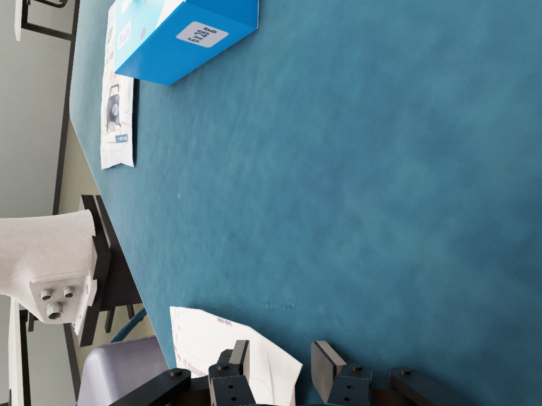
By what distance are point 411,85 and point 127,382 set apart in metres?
0.532

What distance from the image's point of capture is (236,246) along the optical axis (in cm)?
27.4

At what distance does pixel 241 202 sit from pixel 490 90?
172mm

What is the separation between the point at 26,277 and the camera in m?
0.538

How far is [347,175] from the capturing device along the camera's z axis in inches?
7.49

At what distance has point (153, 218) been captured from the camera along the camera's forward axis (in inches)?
16.32

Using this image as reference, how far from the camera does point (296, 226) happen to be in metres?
0.220

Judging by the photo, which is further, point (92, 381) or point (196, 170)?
point (92, 381)

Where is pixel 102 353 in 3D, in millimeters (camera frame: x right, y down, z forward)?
(-248, 221, 545)

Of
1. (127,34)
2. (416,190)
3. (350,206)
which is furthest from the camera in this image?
(127,34)

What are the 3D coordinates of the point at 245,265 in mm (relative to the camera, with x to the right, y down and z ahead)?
(-18, 44, 264)

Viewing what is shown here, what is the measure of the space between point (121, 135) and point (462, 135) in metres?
0.446

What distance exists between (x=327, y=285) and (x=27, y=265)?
0.513 metres

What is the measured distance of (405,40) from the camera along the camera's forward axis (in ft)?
0.542

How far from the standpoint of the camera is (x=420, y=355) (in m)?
0.155

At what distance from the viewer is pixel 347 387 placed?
4.99 inches

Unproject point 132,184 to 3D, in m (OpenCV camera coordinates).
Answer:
(-0.181, -0.024, 0.483)

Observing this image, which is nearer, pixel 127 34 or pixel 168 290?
pixel 127 34

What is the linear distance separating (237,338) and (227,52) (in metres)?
0.212

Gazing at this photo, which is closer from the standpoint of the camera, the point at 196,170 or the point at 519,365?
the point at 519,365

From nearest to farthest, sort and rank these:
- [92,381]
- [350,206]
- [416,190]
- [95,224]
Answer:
1. [416,190]
2. [350,206]
3. [92,381]
4. [95,224]

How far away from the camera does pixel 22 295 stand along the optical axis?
56.1cm

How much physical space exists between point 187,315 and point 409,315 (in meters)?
0.169
